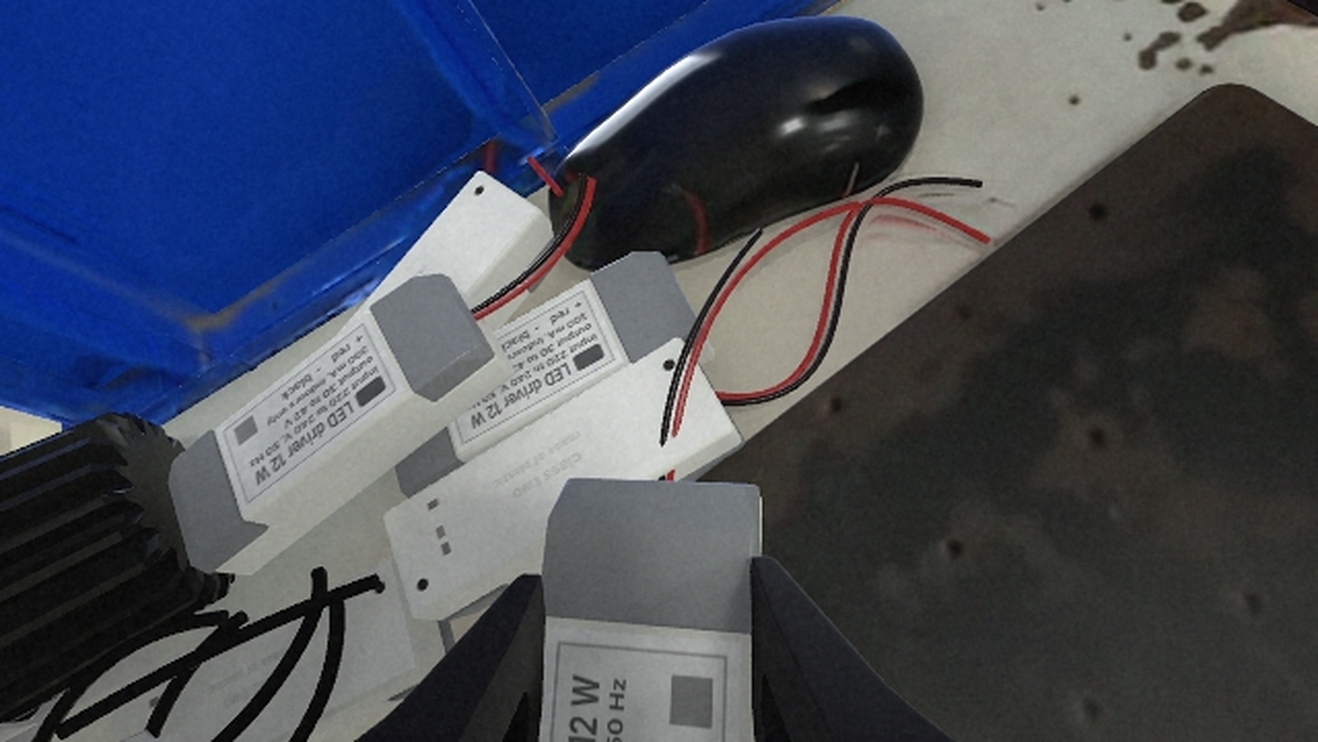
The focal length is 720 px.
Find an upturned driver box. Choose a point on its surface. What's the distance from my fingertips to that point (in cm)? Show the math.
Where the fingertips would meet: pixel (646, 599), depth ≈ 10.1 cm
Upturned driver box: pixel (499, 518), depth ≈ 17.9 cm
Forward = object depth − fingertip depth = 17.9 − 10.1 = 7.8 cm
Right of the fingertips ≈ -3.8 cm
Down from the fingertips ≈ 0.5 cm
Distance = √(forward² + right² + down²) = √(7.8² + (-3.8)² + 0.5²) = 8.7 cm
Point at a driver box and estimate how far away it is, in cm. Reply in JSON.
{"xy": [604, 318], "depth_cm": 19.0}
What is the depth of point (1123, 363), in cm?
16.3
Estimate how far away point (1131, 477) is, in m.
0.154
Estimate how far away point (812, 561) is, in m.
0.167
